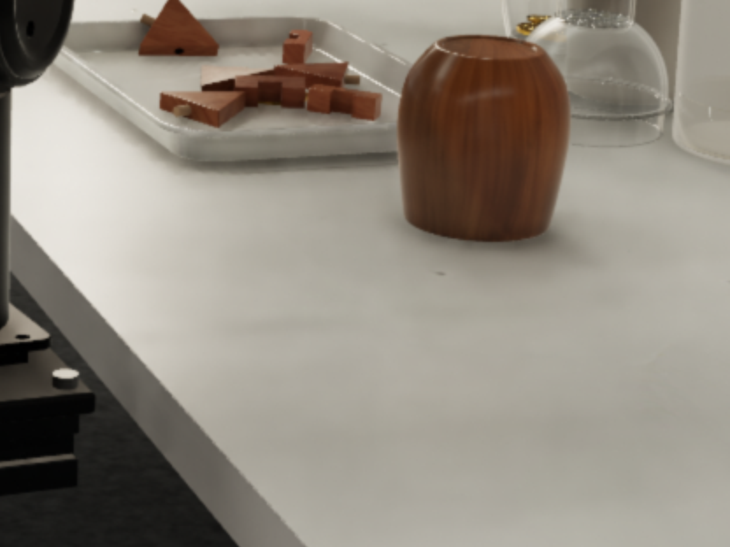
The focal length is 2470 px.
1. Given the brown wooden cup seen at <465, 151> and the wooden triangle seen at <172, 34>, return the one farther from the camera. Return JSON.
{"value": "wooden triangle"}
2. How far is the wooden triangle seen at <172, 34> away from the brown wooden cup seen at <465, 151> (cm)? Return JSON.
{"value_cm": 34.6}
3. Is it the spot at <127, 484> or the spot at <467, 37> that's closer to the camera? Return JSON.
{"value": "spot at <467, 37>"}
